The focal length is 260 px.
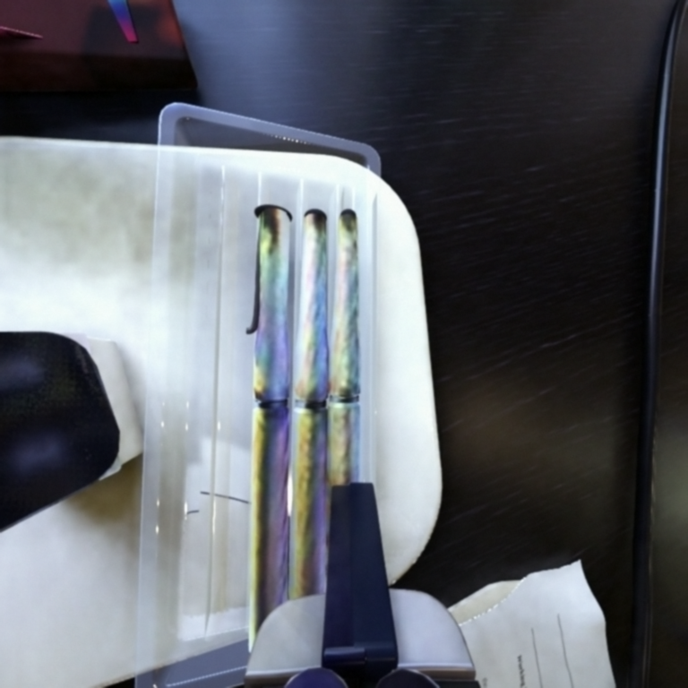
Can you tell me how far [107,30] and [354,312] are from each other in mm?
124

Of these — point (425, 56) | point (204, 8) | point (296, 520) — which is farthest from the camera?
point (425, 56)

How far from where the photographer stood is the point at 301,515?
3.04 inches

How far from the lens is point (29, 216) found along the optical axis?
0.080m

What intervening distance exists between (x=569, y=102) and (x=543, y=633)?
0.272m

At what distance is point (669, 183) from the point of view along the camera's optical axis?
6.16 inches

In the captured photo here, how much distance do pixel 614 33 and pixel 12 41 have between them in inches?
11.32

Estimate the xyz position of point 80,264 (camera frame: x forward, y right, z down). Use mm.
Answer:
(82, -85, -25)

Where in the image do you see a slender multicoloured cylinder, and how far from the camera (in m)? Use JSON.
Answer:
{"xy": [315, 374], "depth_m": 0.079}

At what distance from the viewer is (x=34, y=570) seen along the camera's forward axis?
7.6cm

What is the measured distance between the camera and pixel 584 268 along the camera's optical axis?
0.456ft

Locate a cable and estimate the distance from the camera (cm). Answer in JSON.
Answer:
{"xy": [649, 348], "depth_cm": 14.0}

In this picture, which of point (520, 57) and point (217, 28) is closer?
point (217, 28)

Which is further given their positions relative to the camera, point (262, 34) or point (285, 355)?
point (262, 34)

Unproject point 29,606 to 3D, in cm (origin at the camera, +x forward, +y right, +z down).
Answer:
(7.5, -9.3, 7.7)

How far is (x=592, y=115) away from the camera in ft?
0.477

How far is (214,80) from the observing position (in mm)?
103

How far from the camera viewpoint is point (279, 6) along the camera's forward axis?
0.360 feet

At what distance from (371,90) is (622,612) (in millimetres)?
290
